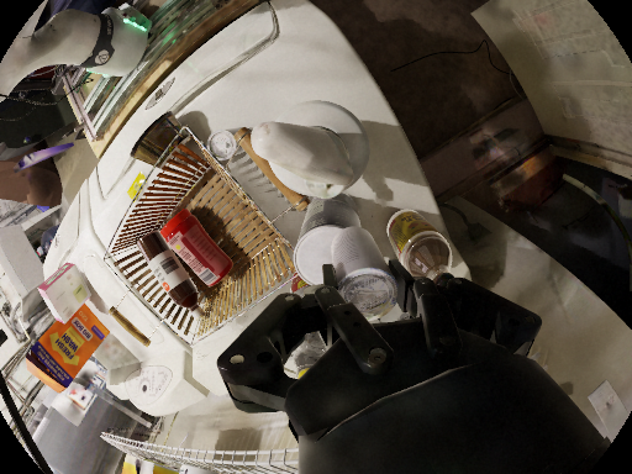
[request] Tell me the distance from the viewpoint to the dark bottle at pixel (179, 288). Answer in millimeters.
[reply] 399 mm.
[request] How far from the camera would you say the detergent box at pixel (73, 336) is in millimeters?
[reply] 455 mm.
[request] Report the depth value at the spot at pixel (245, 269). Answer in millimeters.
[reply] 443 mm.
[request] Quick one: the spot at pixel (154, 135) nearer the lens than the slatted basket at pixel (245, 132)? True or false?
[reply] False.
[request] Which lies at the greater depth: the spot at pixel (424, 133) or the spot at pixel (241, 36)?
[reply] The spot at pixel (424, 133).
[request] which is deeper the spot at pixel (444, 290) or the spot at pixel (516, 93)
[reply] The spot at pixel (516, 93).
